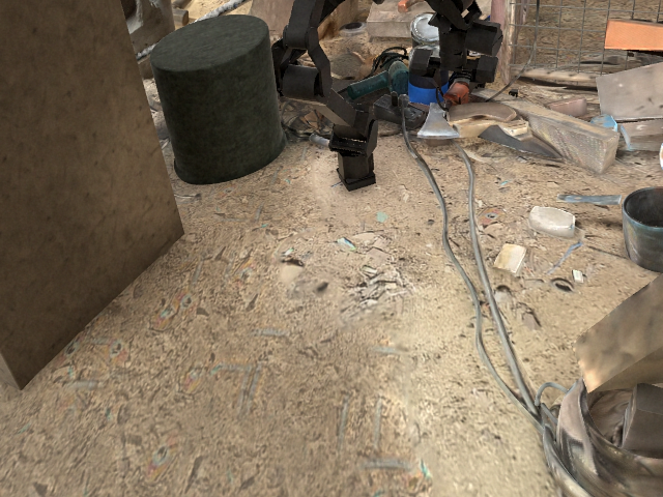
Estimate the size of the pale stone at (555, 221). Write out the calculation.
True size: about 9.2 cm
Edge pixels: (528, 215), (574, 226)
Apparent size = sqrt((574 - 528)^2 + (226 - 215)^2) = 47 px
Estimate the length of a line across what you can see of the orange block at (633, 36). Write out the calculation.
True size: about 6.5 cm
Edge pixels: (633, 49), (635, 18)
Apparent size = sqrt((635 - 633)^2 + (49 - 18)^2) = 31 px
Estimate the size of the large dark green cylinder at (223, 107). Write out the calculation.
True size: about 34.1 cm
Edge pixels: (203, 19), (239, 177)
Apparent size = sqrt((239 - 203)^2 + (177 - 19)^2) = 162 px
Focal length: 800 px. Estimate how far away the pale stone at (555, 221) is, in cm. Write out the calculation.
Distance = focal length * true size / apparent size = 800 * 9.2 / 47 = 156.6 cm
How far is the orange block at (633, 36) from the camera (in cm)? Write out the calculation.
Distance = focal length * true size / apparent size = 800 * 6.5 / 31 = 167.7 cm
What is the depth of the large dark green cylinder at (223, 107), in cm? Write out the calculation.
Distance = focal length * true size / apparent size = 800 * 34.1 / 162 = 168.4 cm
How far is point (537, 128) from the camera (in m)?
1.700
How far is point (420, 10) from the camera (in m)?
2.156
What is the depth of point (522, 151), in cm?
167.2
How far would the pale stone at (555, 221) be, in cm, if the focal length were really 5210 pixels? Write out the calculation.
Distance = focal length * true size / apparent size = 5210 * 9.2 / 47 = 1019.8 cm
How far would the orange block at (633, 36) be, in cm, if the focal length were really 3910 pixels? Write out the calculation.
Distance = focal length * true size / apparent size = 3910 * 6.5 / 31 = 819.8 cm
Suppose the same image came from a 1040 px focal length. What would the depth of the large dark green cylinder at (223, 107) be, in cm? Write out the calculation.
Distance = focal length * true size / apparent size = 1040 * 34.1 / 162 = 218.9 cm
